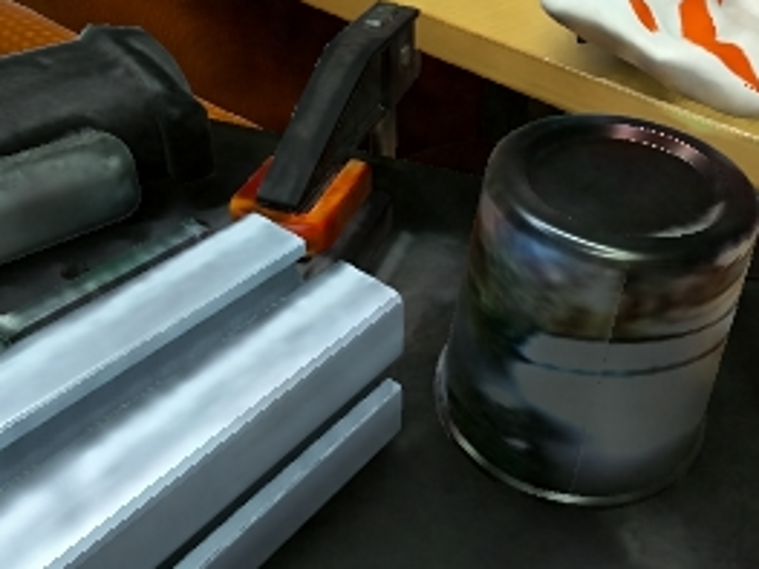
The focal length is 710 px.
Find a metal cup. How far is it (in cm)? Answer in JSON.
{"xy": [558, 301], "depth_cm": 12.6}
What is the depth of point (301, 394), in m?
0.111
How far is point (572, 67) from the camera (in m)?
0.420
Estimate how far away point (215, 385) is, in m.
0.105
